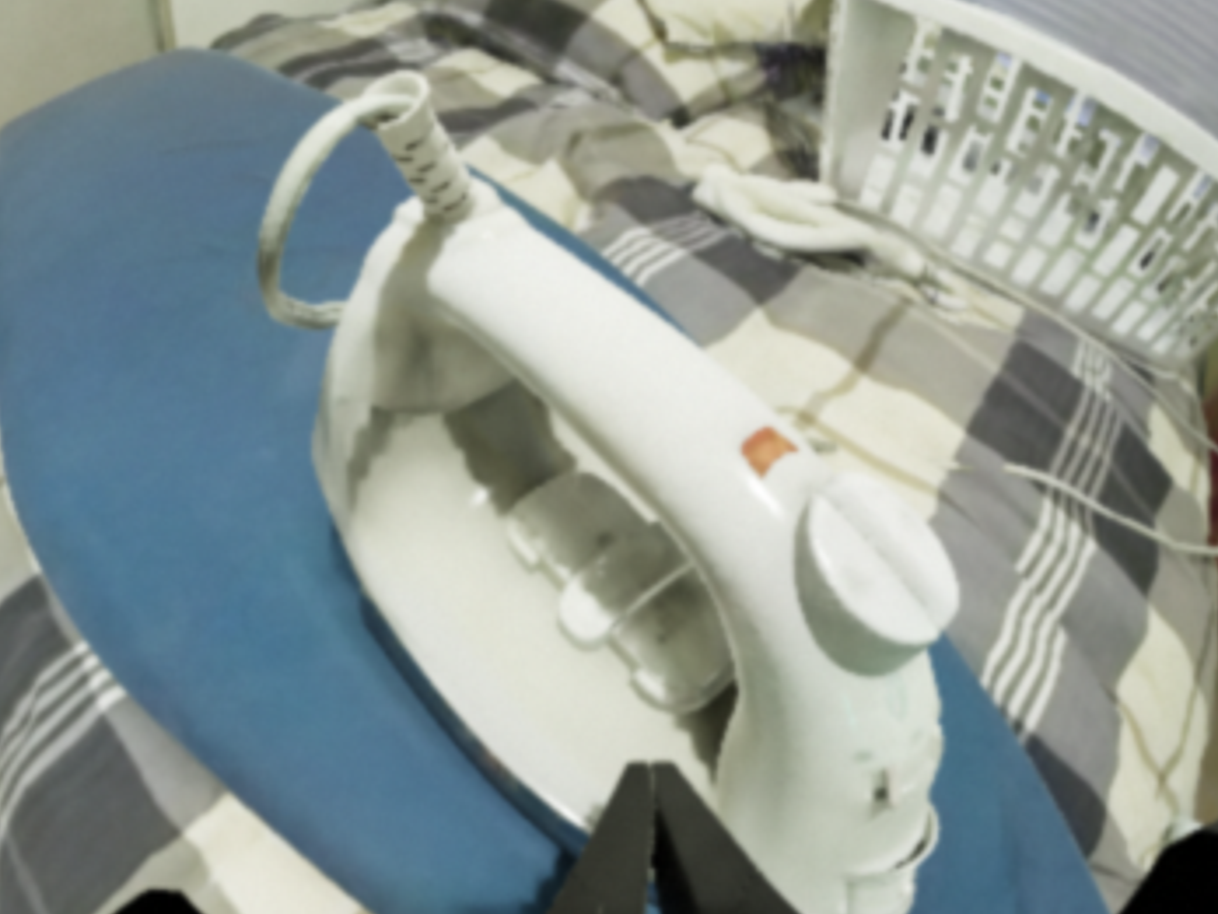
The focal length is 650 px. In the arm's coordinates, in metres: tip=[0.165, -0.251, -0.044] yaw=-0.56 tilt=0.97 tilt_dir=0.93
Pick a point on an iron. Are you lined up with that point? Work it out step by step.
Iron: pixel (488, 428)
Spot straight below the gripper: (613, 818)
Offset right in the picture: about -0.040 m
Offset up in the picture: about 0.103 m
Picture right, in the arm's axes = (cos(yaw), sin(yaw)) = (cos(-0.56), sin(-0.56)) = (0.847, -0.531)
Picture up, in the arm's axes = (-sin(yaw), cos(yaw)) = (0.531, 0.847)
Move = offset right * picture right + offset up * picture up = -0.040 * (0.847, -0.531) + 0.103 * (0.531, 0.847) = (0.021, 0.108) m
Target = tip + move = (0.165, -0.251) + (0.021, 0.108) = (0.186, -0.143) m
Length of the move = sqrt(0.021^2 + 0.108^2) = 0.110 m
Lined up (within 0.02 m)? 0.110 >= 0.02, so no
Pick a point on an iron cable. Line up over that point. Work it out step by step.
Iron cable: pixel (425, 155)
Spot straight below the gripper: (613, 818)
Offset right in the picture: about -0.051 m
Offset up in the picture: about 0.097 m
Picture right, in the arm's axes = (cos(yaw), sin(yaw)) = (cos(-0.56), sin(-0.56)) = (0.847, -0.531)
Picture up, in the arm's axes = (-sin(yaw), cos(yaw)) = (0.531, 0.847)
Move = offset right * picture right + offset up * picture up = -0.051 * (0.847, -0.531) + 0.097 * (0.531, 0.847) = (0.008, 0.109) m
Target = tip + move = (0.165, -0.251) + (0.008, 0.109) = (0.173, -0.142) m
Length of the move = sqrt(0.008^2 + 0.109^2) = 0.109 m
Lined up before moving (within 0.02 m)? 0.109 >= 0.02, so no
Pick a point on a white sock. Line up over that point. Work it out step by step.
White sock: pixel (792, 236)
Spot straight below the gripper: (613, 818)
Offset right in the picture: about 0.143 m
Offset up in the picture: about 0.388 m
Picture right, in the arm's axes = (cos(yaw), sin(yaw)) = (cos(-0.56), sin(-0.56)) = (0.847, -0.531)
Picture up, in the arm's axes = (-sin(yaw), cos(yaw)) = (0.531, 0.847)
Move = offset right * picture right + offset up * picture up = 0.143 * (0.847, -0.531) + 0.388 * (0.531, 0.847) = (0.327, 0.253) m
Target = tip + move = (0.165, -0.251) + (0.327, 0.253) = (0.492, 0.002) m
Length of the move = sqrt(0.327^2 + 0.253^2) = 0.413 m
Lined up before moving (within 0.02 m)? 0.413 >= 0.02, so no
